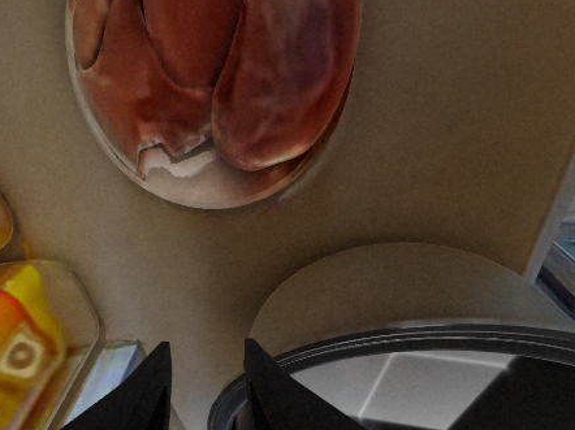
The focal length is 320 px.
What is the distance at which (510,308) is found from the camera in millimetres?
174

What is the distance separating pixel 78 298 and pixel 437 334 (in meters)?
0.28

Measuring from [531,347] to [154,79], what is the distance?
20.2 centimetres

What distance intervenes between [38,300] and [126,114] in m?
0.17

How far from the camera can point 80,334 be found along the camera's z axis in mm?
250

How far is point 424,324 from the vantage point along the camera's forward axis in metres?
0.14

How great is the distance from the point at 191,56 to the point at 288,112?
0.05m

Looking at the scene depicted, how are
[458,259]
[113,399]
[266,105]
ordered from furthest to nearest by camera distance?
1. [458,259]
2. [266,105]
3. [113,399]

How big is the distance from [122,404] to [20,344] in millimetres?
218

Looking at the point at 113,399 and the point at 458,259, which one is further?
the point at 458,259

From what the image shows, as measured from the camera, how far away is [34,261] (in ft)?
0.79

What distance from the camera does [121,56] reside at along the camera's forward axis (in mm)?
156

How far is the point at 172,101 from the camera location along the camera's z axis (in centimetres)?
16.9

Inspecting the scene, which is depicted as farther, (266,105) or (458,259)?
(458,259)

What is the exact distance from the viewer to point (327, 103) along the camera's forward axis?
0.17 m

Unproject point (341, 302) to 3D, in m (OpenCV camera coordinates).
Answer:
(0.025, 0.050, 0.183)

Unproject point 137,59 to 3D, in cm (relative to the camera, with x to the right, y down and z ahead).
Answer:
(-7.8, -7.6, 15.8)

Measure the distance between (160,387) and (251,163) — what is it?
0.13m

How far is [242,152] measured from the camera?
0.597 ft

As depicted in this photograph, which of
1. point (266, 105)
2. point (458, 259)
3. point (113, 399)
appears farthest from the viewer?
point (458, 259)

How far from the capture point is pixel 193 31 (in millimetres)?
155

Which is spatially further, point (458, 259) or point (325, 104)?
point (458, 259)

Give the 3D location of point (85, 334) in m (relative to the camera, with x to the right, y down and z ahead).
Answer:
(-0.200, 0.116, 0.258)
